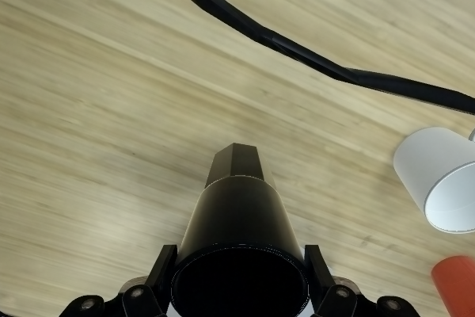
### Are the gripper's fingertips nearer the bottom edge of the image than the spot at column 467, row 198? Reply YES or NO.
YES.

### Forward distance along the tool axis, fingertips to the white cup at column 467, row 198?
About 3.4 inches.

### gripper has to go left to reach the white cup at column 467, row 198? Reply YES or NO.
NO.

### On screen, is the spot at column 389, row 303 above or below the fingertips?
Below.

